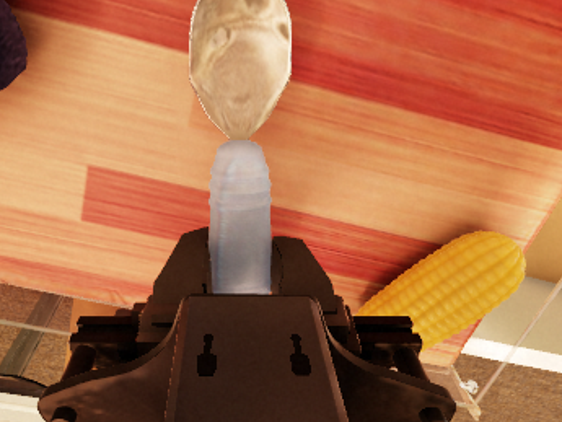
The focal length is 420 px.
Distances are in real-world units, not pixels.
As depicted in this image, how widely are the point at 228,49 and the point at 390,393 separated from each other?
0.338ft

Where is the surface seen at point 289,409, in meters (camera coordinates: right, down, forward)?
(0.001, 0.030, 0.066)

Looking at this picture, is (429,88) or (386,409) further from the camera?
(429,88)

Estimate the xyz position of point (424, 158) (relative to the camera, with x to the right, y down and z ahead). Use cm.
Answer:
(6.4, -2.4, 19.6)

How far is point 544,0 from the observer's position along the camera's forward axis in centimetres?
16.8

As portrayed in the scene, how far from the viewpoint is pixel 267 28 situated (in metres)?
0.123

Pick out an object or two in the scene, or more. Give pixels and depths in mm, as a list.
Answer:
- spoon [251,41]: 126 mm

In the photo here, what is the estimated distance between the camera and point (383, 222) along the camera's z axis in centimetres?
21.0

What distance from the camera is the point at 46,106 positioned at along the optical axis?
0.162 m

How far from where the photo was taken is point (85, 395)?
95 mm

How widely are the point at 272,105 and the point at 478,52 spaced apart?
9.6 centimetres

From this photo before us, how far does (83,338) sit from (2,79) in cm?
9.9

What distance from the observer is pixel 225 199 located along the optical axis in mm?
136

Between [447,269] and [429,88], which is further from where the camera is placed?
[447,269]

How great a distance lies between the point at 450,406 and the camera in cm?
10.8

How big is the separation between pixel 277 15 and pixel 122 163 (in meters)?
0.099

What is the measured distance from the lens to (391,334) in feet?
0.404

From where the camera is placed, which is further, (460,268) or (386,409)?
(460,268)
